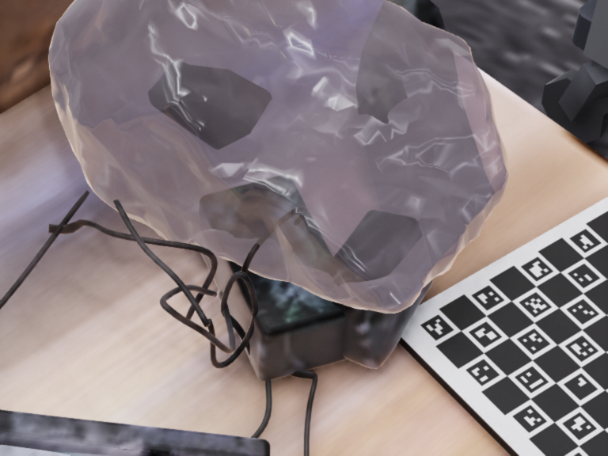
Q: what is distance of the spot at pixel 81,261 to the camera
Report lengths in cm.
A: 121.7
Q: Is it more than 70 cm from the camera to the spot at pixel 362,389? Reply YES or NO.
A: YES
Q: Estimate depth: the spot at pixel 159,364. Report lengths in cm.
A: 117.2
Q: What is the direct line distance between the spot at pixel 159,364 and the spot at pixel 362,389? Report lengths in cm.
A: 11.6
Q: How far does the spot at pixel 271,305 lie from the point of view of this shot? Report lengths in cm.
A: 114.7
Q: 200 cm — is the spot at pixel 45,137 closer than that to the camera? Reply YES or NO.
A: YES
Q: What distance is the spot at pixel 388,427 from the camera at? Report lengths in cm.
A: 115.6
